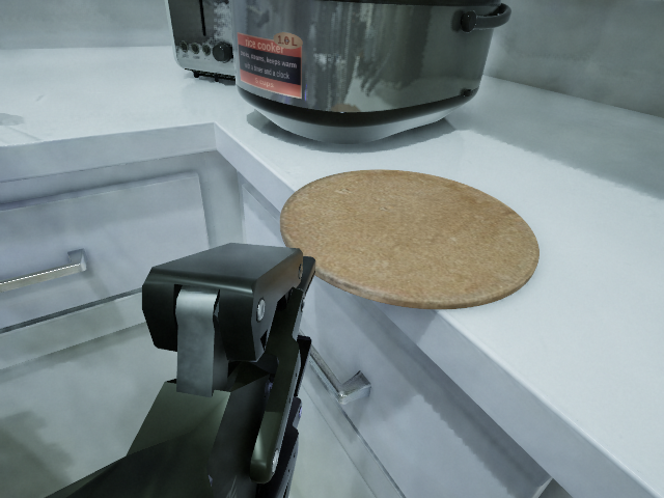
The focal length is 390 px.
Operator: How far from the camera would you say the brown round disc at <479, 243> is?
Options: 0.268 m | 0.426 m | 0.168 m | 0.106 m
Robot: 0.268 m
Operator: From where this photo was taken, how far away is point <559, 402>?
Options: 0.343 m | 0.172 m | 0.044 m | 0.087 m
Robot: 0.172 m
Operator: Is point <588, 315> at a shallower depth than point <410, 426>?
Options: No | Yes
Robot: Yes
Operator: Distance from camera to point <489, 78>: does it exceed 1.5 m?
Options: Yes | No
Robot: No
Operator: What depth does the camera see point <612, 346> at?
Options: 0.202 m | 0.409 m | 0.288 m
Robot: 0.202 m
Operator: Find the real distance, not the image one, between the brown round disc at <479, 243> and point <410, 426>.
Options: 0.160 m | 0.102 m | 0.251 m
Robot: 0.160 m
Operator: Is point <481, 473> nearer the camera than point <97, 408>, or is it the reverse?
Options: point <97, 408> | point <481, 473>
Robot: point <481, 473>
Operator: Work out how far point <559, 402> is from point <612, 346>.
Options: 0.017 m | 0.057 m | 0.031 m | 0.010 m
Robot: 0.057 m
